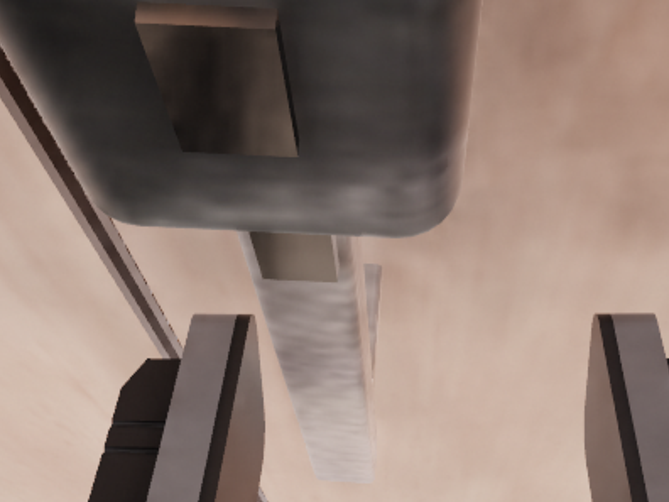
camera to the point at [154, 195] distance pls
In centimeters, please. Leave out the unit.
8.3
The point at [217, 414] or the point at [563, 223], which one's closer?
point at [217, 414]
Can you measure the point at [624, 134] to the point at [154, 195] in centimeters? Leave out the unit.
7.6
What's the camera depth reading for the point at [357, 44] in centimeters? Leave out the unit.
6.4
